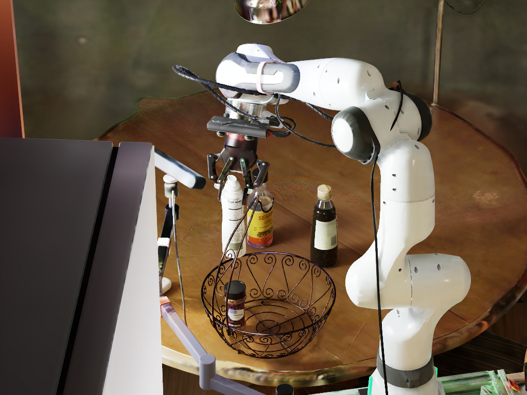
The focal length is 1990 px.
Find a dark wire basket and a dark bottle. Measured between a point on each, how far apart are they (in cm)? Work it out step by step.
Dark wire basket: at (218, 323), depth ≈ 436.5 cm
Dark bottle: at (329, 227), depth ≈ 464.8 cm
Difference in the image plane ≈ 32.5 cm
Depth difference = 464.8 - 436.5 = 28.3 cm
Distance = sqrt(difference in the image plane^2 + depth difference^2) = sqrt(32.5^2 + 28.3^2) = 43.1 cm
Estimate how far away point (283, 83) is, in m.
4.156
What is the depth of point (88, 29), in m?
5.363
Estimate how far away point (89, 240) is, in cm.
316.1
